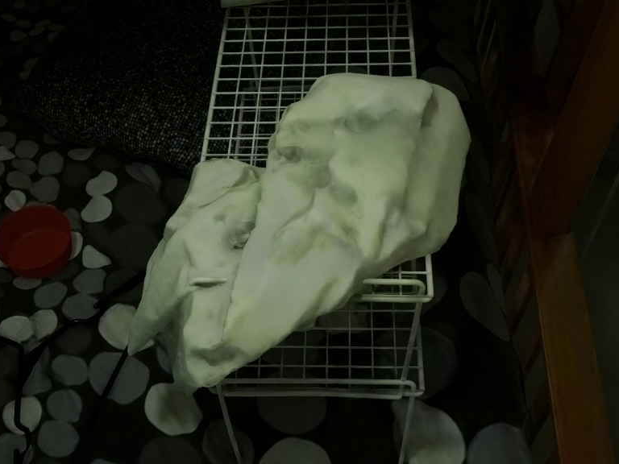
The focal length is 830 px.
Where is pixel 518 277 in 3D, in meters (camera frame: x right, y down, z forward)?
(0.569, 0.124, 2.297)

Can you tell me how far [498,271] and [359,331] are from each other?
295 millimetres

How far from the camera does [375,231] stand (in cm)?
79.6

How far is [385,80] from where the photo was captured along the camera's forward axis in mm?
912

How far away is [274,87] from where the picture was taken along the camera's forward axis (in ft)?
4.326

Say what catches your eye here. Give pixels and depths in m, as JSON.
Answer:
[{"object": "white cloth", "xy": [322, 198], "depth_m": 0.803}, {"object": "white wire shelf rack", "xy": [419, 350], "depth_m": 0.994}, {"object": "black hanger", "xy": [25, 370], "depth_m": 1.130}, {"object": "red bowl", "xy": [35, 247], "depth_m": 1.301}]

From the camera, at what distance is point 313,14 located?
1.520 metres

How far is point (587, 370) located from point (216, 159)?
0.518m

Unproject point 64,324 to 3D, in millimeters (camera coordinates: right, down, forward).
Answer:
(-353, 133, 1187)

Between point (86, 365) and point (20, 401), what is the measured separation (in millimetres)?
99

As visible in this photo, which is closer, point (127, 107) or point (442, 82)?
point (127, 107)

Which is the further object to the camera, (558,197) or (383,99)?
(558,197)

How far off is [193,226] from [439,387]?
45.1 cm

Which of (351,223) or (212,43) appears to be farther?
(212,43)

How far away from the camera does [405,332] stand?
3.863ft

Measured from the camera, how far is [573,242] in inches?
45.95

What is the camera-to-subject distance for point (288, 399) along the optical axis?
44.06 inches

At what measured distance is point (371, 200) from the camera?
0.810m
